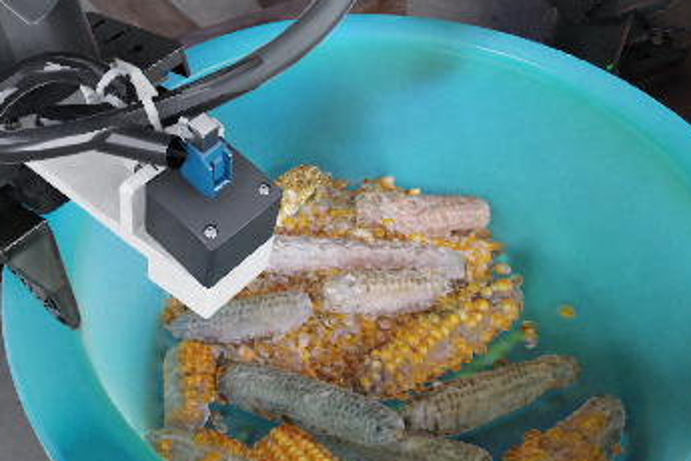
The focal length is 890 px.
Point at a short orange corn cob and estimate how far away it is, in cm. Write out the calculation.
Location: (191, 391)
Edges: (164, 384), (214, 384)
Span in pixels = 214 − 164 = 50 px
Real span ≈ 3.1 cm
Depth = focal length × real span / span in pixels = 890 × 3.1 / 50 = 55.2 cm
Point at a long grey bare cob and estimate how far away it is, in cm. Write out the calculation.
Location: (335, 405)
Edges: (302, 428), (316, 379)
Span in pixels = √((316 − 302)² + (428 − 379)²) = 51 px
Real span ≈ 2.9 cm
Depth = focal length × real span / span in pixels = 890 × 2.9 / 51 = 50.6 cm
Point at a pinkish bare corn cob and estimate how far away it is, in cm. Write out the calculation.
Location: (415, 207)
Edges: (383, 216), (490, 216)
Span in pixels = 490 − 383 = 107 px
Real span ≈ 8.0 cm
Depth = focal length × real span / span in pixels = 890 × 8.0 / 107 = 66.5 cm
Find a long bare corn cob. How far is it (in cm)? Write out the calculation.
Location: (517, 385)
Edges: (484, 370), (495, 418)
Span in pixels = √((495 − 484)² + (418 − 370)²) = 49 px
Real span ≈ 2.9 cm
Depth = focal length × real span / span in pixels = 890 × 2.9 / 49 = 52.7 cm
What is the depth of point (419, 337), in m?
0.545
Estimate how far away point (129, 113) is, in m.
0.245
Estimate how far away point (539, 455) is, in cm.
48.4
